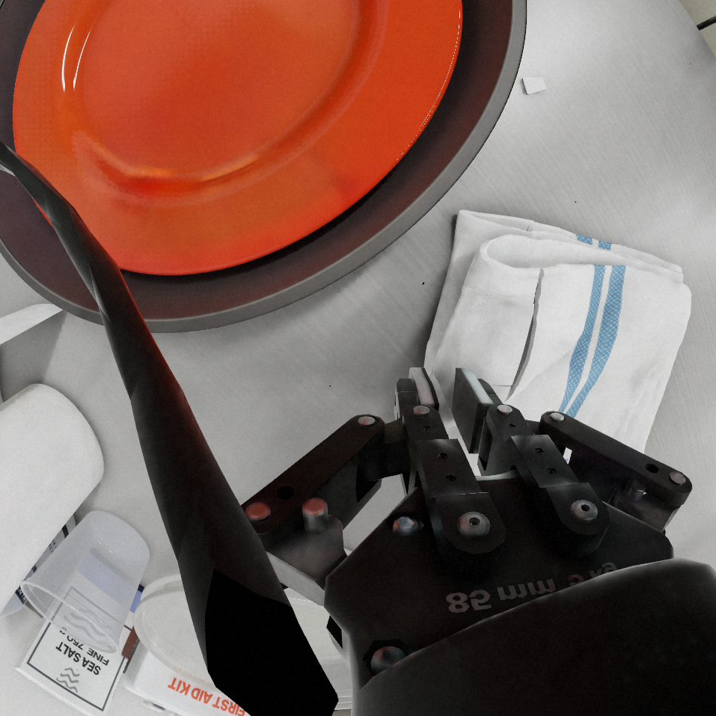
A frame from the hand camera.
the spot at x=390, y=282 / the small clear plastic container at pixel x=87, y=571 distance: 31.5 cm
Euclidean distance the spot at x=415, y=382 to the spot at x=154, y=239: 13.9 cm
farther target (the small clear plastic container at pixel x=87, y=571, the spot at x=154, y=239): the small clear plastic container at pixel x=87, y=571
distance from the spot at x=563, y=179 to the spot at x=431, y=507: 19.2 cm
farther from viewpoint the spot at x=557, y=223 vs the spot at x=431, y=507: the spot at x=557, y=223
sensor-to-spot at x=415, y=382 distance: 14.6 cm
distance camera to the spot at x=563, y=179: 17.4 cm
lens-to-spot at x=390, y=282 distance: 20.0 cm
